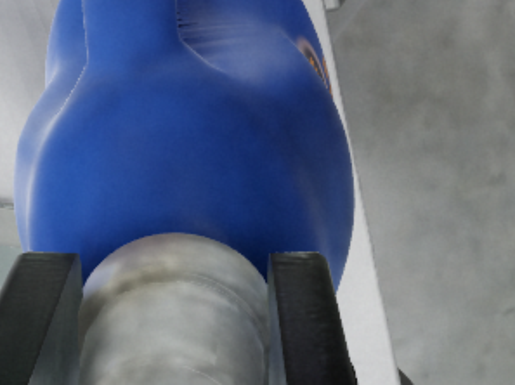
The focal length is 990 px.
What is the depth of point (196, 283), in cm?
11.1
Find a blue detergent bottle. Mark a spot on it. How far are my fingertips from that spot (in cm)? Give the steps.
Where the fingertips would meet: at (174, 323), depth ≈ 11.8 cm
Blue detergent bottle: at (193, 71), depth ≈ 12.6 cm
Forward = object depth - fingertip depth = 12.6 - 11.8 = 0.8 cm
Right of the fingertips ≈ 0.2 cm
Down from the fingertips ≈ -3.1 cm
Distance = √(forward² + right² + down²) = √(0.8² + 0.2² + (-3.1)²) = 3.2 cm
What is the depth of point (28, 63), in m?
0.225
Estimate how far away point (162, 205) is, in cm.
11.9
